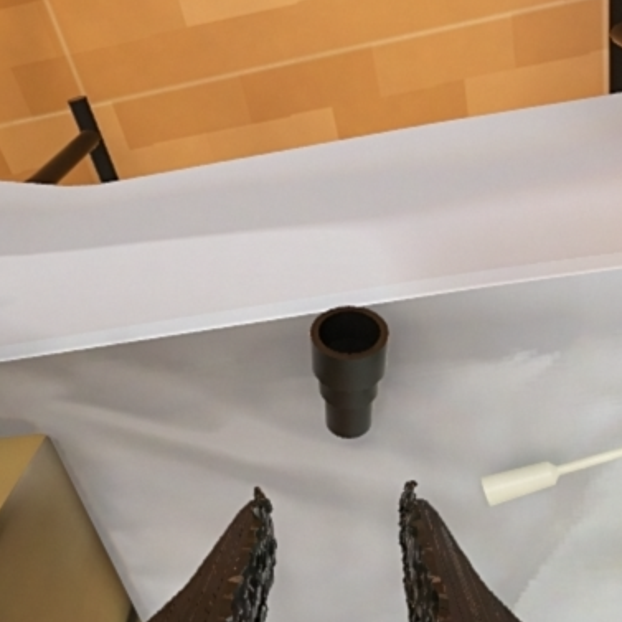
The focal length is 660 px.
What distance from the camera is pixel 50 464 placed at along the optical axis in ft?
0.610

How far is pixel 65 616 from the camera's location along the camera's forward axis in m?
0.184

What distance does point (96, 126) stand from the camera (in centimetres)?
68.2

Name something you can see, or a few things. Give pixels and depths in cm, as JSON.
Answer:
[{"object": "black stepped cylinder", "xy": [360, 367], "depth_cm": 14.7}, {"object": "cream-white rod", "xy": [517, 477], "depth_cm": 18.2}]

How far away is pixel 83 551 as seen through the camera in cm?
19.8

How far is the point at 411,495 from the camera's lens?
127 mm

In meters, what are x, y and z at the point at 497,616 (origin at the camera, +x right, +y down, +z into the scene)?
(0.026, 0.042, 0.094)

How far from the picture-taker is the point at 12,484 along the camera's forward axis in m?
0.171

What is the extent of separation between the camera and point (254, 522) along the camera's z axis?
0.123 meters

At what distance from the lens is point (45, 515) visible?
7.12 inches
